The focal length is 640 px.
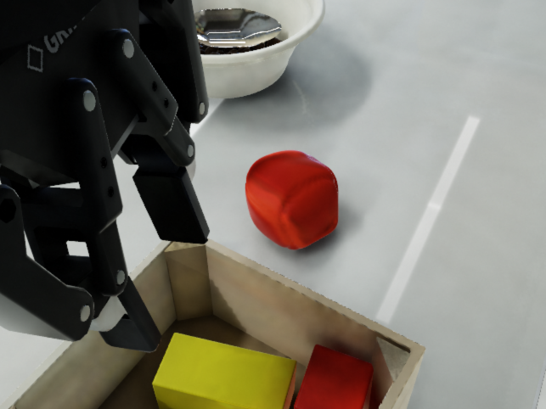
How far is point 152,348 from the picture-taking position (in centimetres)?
22.6

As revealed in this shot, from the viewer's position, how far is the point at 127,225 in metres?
0.400

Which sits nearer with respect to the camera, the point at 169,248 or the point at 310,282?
the point at 169,248

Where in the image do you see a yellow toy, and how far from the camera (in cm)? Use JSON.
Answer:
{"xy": [246, 381], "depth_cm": 29.0}

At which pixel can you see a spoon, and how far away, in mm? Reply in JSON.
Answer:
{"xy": [209, 25], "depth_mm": 508}

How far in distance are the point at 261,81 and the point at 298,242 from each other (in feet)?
0.515

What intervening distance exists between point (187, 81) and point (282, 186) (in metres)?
0.148

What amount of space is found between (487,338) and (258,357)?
131mm

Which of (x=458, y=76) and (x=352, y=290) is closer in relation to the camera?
(x=352, y=290)

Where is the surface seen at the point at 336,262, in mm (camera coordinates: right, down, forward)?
(38, 35, 382)

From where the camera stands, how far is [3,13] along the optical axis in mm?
136

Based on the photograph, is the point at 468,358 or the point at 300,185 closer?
the point at 468,358

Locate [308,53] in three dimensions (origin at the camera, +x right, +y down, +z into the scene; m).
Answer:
(0.029, -0.123, 0.531)

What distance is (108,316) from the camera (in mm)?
201

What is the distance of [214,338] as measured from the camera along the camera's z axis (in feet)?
1.114

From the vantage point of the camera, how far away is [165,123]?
21.2cm

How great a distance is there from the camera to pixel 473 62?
0.523 metres

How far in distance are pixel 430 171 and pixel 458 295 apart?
101mm

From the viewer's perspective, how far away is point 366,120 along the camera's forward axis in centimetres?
47.3
